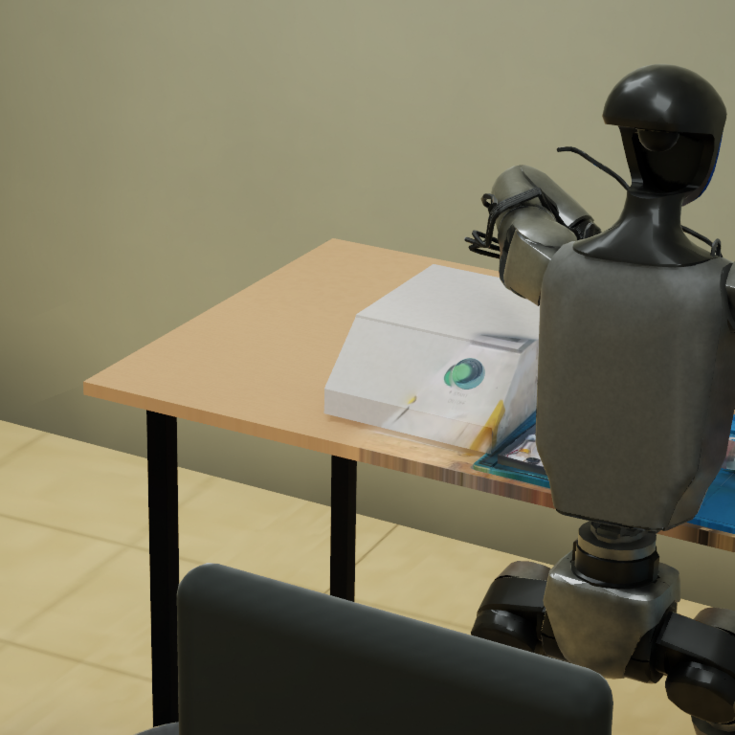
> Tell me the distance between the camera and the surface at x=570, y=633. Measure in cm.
261
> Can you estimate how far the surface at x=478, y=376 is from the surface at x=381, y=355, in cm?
14
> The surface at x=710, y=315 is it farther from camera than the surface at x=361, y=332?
Nope.
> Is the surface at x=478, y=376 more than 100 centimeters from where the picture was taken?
Yep.
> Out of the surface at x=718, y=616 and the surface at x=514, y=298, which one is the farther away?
surface at x=514, y=298
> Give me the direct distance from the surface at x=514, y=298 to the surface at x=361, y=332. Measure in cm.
21
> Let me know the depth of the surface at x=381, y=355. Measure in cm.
295
